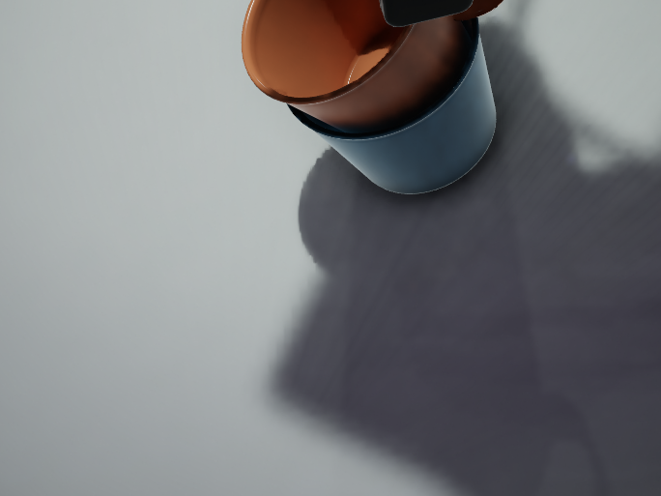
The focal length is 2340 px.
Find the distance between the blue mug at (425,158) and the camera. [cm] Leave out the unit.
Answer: 65.0
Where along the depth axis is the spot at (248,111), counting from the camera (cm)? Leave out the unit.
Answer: 71.1
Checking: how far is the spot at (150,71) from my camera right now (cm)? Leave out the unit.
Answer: 73.4
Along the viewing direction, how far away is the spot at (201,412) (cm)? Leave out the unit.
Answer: 65.8
